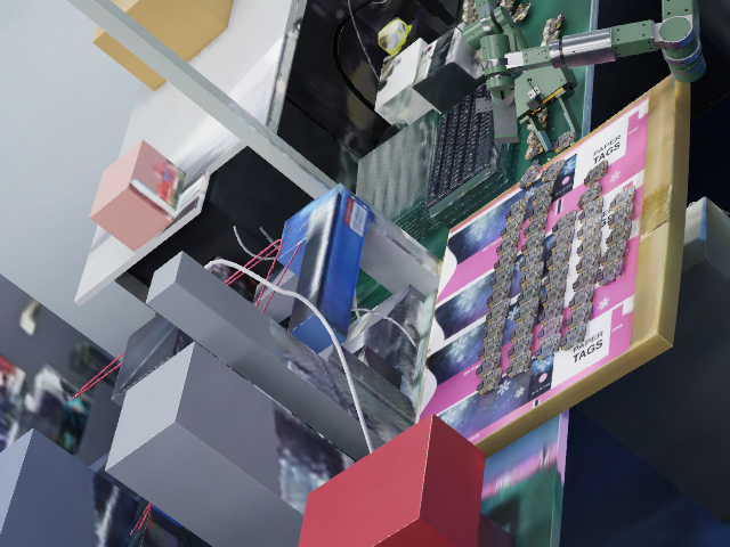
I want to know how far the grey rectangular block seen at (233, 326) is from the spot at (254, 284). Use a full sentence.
distance from the grey rectangular block seen at (233, 326) to the spot at (254, 284) is roughly 77 centimeters
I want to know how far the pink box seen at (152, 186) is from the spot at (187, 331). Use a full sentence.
distance from the pink box seen at (152, 186) to the spot at (187, 331) is roughly 66 centimeters
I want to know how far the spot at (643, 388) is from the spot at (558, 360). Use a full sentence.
distance from the spot at (643, 388) to the spot at (558, 360) is roughly 63 centimeters
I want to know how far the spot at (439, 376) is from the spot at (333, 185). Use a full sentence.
distance from the spot at (439, 376) to the spot at (333, 185) is roughly 58 centimeters
